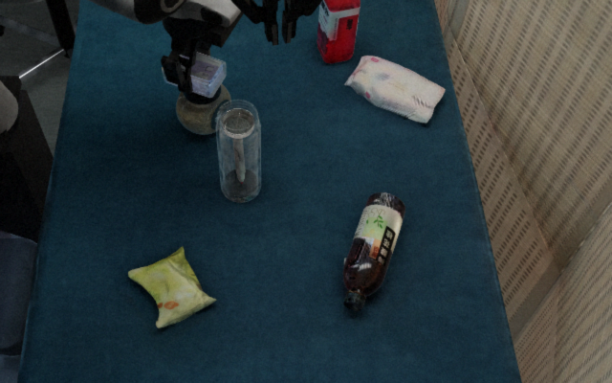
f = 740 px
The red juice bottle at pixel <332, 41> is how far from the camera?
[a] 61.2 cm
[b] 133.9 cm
b
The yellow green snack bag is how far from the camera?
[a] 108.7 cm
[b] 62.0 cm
a
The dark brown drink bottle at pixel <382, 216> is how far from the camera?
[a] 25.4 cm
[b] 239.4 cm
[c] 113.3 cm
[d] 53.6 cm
c
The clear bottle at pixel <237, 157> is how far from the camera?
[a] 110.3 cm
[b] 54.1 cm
a
